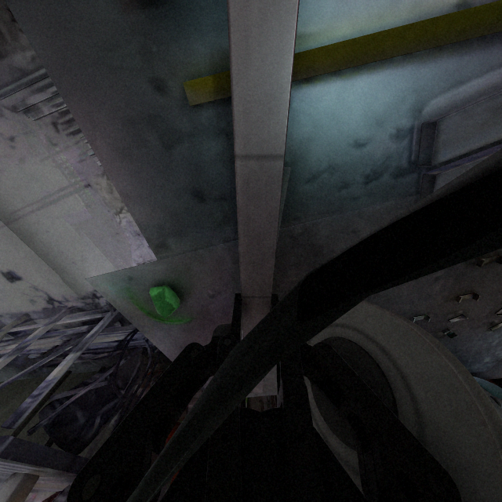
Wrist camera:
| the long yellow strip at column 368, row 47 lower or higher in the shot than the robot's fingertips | Higher |
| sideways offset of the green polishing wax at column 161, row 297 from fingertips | Left: 95 mm |
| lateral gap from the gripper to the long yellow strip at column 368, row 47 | Right: 54 mm |
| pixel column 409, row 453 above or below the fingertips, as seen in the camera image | Below |
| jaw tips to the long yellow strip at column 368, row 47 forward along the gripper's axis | 18 mm |
